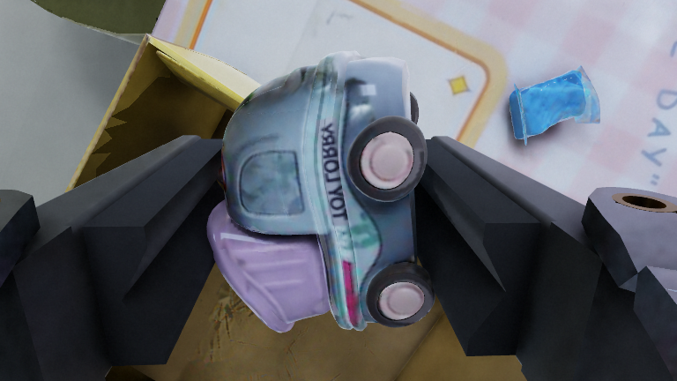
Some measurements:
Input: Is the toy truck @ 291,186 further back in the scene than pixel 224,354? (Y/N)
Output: N
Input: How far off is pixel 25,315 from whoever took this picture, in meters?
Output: 0.040
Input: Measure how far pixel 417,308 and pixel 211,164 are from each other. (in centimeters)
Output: 5.1
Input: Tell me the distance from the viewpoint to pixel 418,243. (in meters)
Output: 0.088
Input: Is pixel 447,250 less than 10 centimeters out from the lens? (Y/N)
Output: Y
